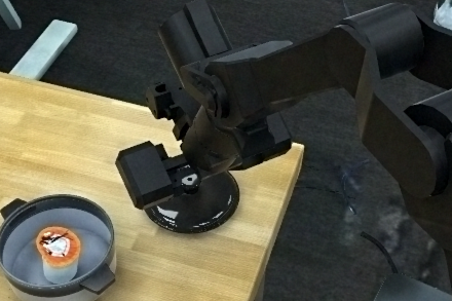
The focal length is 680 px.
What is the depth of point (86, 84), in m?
2.03
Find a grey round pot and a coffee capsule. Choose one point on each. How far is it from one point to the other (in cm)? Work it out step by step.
Grey round pot: at (69, 296), depth ≈ 70.5 cm
Coffee capsule: at (61, 250), depth ≈ 72.7 cm
Gap in the image plane ≈ 4.9 cm
Depth gap = 72.7 − 70.5 = 2.2 cm
Straight-line distance = √(gap in the image plane² + depth gap²) = √(4.9² + 2.2²) = 5.4 cm
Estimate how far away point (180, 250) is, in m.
0.79
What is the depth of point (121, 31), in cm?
219.4
